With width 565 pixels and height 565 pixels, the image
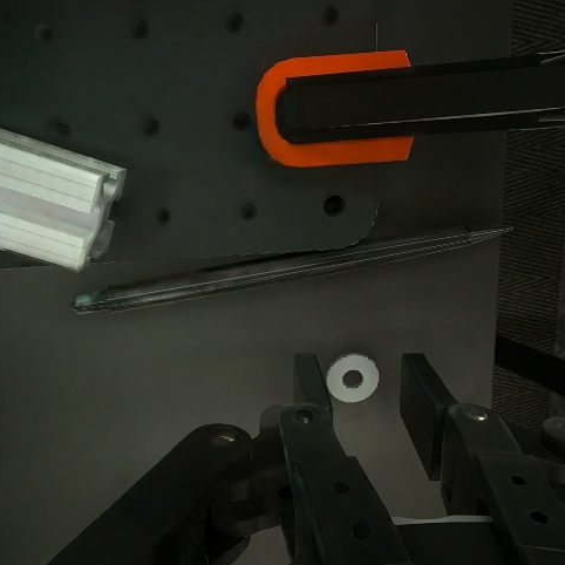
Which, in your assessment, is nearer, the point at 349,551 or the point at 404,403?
the point at 349,551

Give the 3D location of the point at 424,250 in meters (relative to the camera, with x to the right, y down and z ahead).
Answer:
(0.044, -0.010, 0.164)

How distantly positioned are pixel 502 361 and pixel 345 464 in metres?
0.753

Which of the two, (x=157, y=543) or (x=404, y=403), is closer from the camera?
(x=157, y=543)

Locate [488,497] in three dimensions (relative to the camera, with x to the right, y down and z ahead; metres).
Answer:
(0.037, 0.038, 0.094)

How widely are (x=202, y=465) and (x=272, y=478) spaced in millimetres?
18

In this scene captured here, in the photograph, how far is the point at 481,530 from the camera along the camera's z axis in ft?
0.301

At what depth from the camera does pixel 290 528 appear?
0.371 feet

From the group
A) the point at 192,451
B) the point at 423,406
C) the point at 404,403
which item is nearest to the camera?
the point at 192,451

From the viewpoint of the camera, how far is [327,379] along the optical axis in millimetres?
181

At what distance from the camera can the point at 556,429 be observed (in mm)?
121

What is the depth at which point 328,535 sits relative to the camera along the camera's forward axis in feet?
0.257

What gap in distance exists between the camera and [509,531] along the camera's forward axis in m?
0.084

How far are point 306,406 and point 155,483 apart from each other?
38 mm

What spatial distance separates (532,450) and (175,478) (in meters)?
0.079

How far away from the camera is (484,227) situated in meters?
0.164

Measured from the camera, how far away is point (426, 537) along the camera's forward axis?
0.090 m
